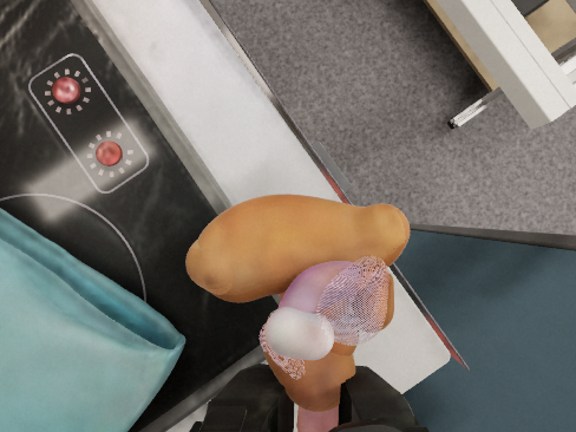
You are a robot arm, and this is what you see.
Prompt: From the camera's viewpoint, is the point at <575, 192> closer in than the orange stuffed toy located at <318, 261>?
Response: no

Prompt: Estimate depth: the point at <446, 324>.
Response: 32.6 centimeters

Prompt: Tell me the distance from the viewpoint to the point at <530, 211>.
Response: 83.0 centimeters

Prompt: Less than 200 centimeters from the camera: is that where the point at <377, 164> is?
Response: yes

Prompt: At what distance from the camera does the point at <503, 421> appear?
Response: 19.9 centimeters

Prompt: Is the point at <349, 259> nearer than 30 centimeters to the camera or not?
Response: yes

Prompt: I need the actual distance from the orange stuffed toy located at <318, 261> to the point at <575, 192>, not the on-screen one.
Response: 91.6 centimeters

